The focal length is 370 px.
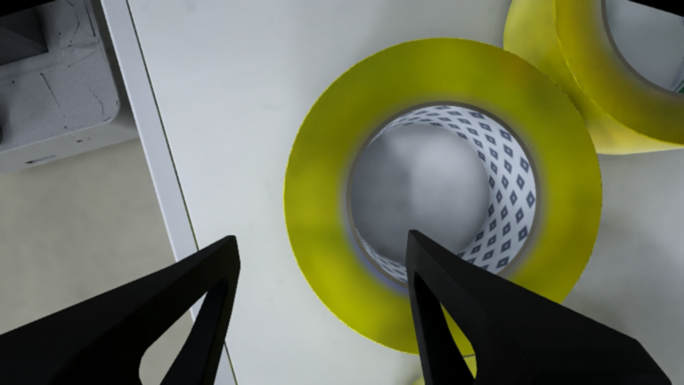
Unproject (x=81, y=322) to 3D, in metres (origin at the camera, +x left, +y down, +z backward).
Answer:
(0.046, 0.023, -0.066)

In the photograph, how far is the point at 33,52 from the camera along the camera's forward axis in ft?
2.683

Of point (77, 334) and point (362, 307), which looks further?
point (362, 307)

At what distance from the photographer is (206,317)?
11.3 centimetres

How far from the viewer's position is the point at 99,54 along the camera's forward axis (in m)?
0.834

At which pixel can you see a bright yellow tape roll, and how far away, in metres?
[548, 234], 0.154 metres

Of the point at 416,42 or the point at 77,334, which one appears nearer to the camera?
the point at 77,334

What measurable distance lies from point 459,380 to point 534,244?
0.079m

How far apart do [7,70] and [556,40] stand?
1.105 metres

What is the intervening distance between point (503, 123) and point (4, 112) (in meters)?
1.083

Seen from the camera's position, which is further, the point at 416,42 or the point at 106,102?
the point at 106,102

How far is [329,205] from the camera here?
153 mm

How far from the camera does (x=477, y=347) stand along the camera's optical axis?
0.225 feet

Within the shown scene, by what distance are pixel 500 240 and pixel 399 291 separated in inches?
2.26

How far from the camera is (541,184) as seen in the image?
0.502 feet

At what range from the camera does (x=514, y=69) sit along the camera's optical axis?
15.2cm

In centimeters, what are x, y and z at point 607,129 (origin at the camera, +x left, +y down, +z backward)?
(-11.6, -2.7, -16.2)

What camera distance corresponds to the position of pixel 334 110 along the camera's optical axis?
0.152 m
